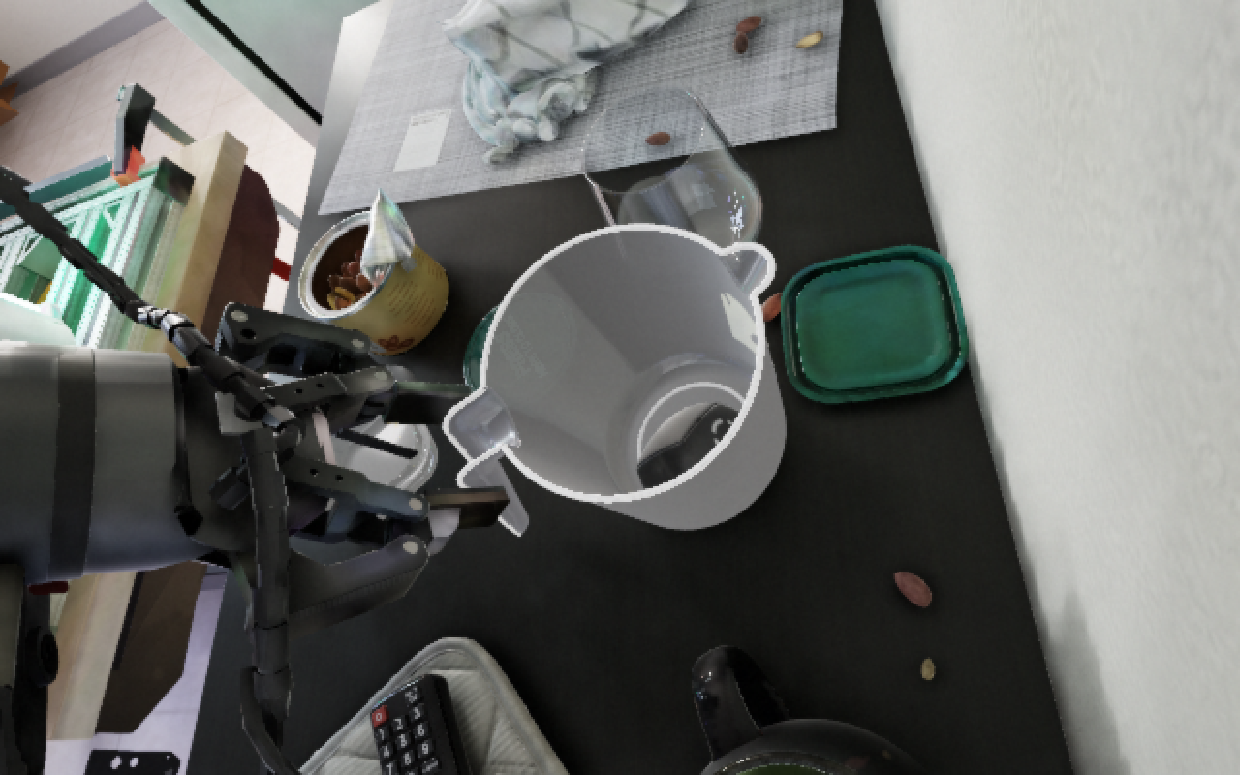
Of the black remote control at (413, 748) and the yellow open can at (423, 301), the one with the larger depth is the yellow open can.
The real-world width of the green square lid at (849, 343) is close to 3.6 in.
